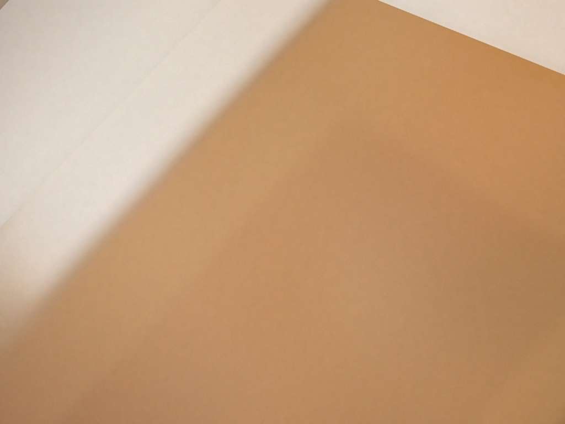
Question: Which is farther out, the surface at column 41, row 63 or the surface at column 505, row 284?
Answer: surface at column 41, row 63

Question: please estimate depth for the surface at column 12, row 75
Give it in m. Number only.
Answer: 0.610

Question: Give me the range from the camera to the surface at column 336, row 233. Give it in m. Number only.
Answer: 0.427

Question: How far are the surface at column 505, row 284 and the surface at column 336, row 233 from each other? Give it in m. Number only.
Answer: 0.064

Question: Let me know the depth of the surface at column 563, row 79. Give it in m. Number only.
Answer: 0.415

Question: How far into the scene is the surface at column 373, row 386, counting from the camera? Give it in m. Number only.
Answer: 0.388

